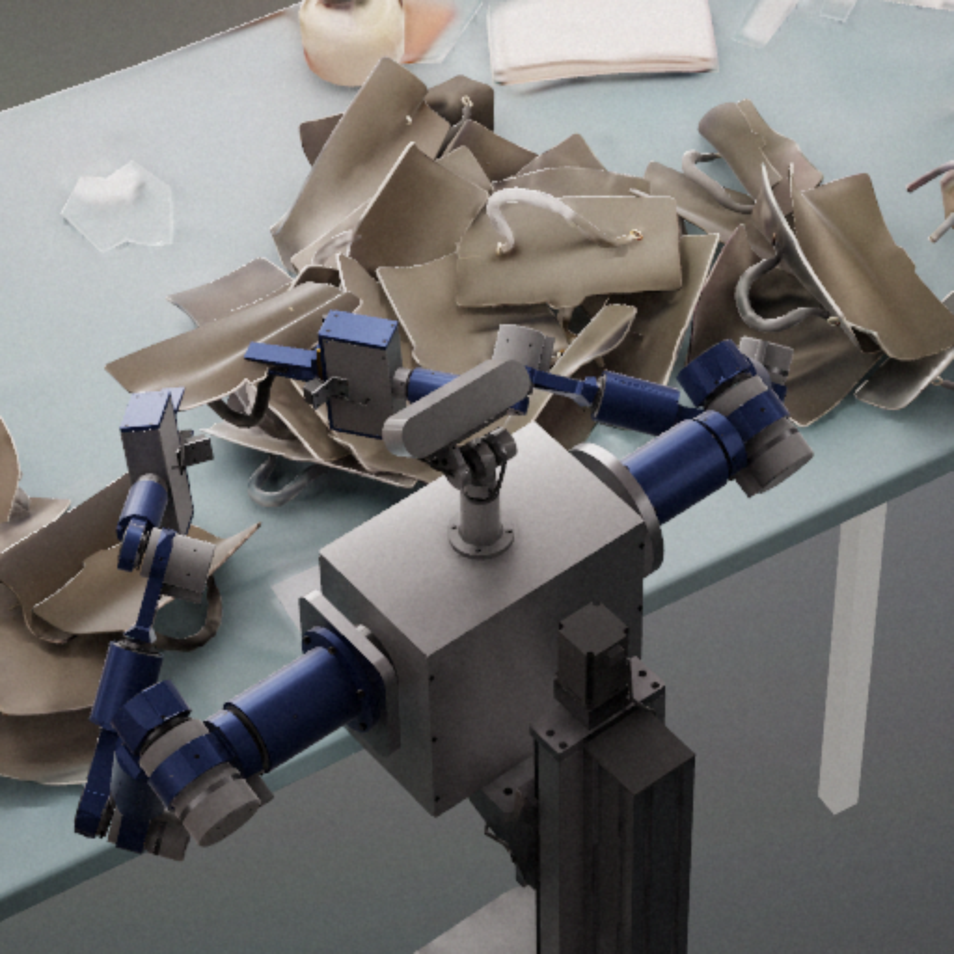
What's the actual width across the white scrap?
A) 31 centimeters B) 7 centimeters C) 3 centimeters D) 15 centimeters

D) 15 centimeters

From the taupe bag panel seen at <213, 377>, how far is the white scrap seen at <142, 218>?
A) 32 centimeters B) 70 centimeters

B) 70 centimeters

The taupe bag panel seen at <213, 377> and the white scrap: which of them is farther from the lens?
A) the white scrap B) the taupe bag panel

A) the white scrap

